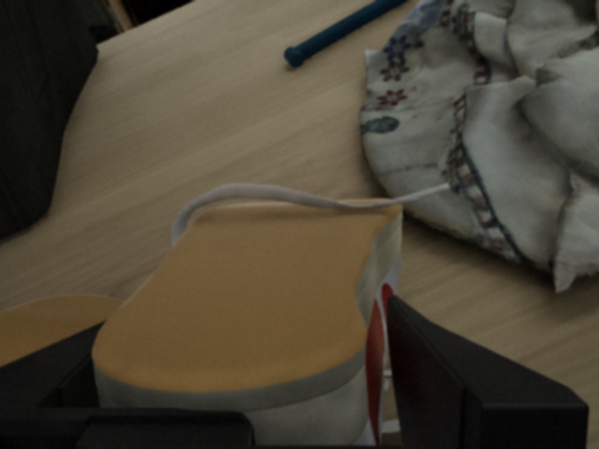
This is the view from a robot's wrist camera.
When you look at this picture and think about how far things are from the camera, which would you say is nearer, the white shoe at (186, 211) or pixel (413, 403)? Pixel (413, 403) sits closer.
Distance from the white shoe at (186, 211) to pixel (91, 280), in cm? ~17.1 cm
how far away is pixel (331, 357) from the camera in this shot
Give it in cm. Pixel (331, 357) sits about 12.2 cm away.
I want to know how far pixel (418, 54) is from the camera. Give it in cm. Estimated at 45.9 cm.
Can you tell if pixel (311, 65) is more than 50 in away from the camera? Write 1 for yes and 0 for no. 0
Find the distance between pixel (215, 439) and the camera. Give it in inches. Depth: 4.2 in.
